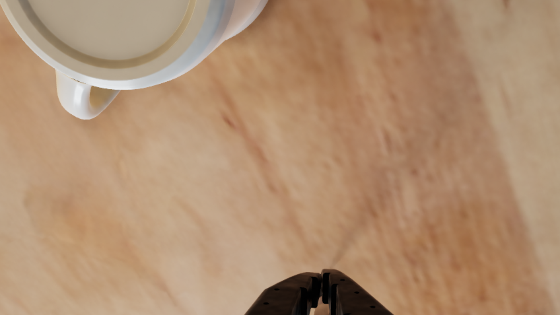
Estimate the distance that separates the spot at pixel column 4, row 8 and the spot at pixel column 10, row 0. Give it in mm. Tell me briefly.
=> Straight line: 4 millimeters.
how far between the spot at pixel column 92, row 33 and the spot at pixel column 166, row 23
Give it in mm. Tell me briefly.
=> Roughly 22 millimeters in a straight line.
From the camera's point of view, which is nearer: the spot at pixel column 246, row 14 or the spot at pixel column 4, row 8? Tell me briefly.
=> The spot at pixel column 4, row 8, it seems.
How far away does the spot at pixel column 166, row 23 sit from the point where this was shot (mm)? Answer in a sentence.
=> The spot at pixel column 166, row 23 sits about 159 millimeters away.
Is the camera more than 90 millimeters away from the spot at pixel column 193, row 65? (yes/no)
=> yes
